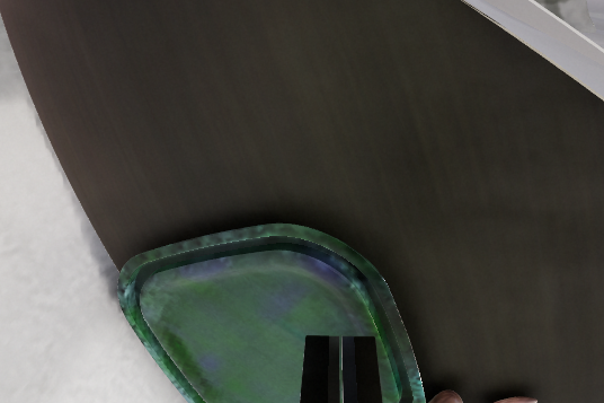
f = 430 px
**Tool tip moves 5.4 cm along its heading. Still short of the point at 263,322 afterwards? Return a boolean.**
False

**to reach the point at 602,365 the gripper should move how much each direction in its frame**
8.4 cm to the right, then 2.0 cm down, then 0.9 cm forward.

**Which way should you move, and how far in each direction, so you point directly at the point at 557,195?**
5.2 cm to the right, then 3.6 cm up.

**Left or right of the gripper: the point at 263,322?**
Left.

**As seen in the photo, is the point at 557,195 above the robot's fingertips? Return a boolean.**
True.

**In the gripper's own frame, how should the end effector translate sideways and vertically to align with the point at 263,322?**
2.3 cm to the left, then 1.3 cm down.

